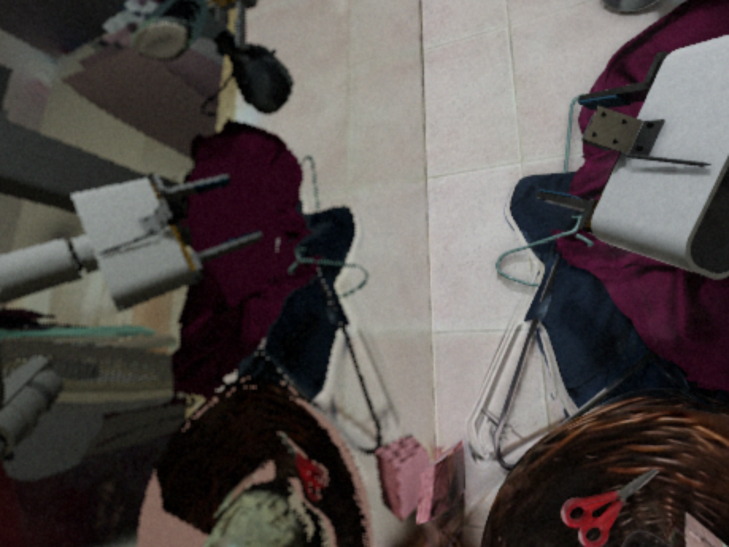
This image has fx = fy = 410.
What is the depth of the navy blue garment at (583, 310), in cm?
56.0
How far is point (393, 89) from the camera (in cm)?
61.0
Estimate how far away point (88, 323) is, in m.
0.188
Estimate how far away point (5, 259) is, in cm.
16.3
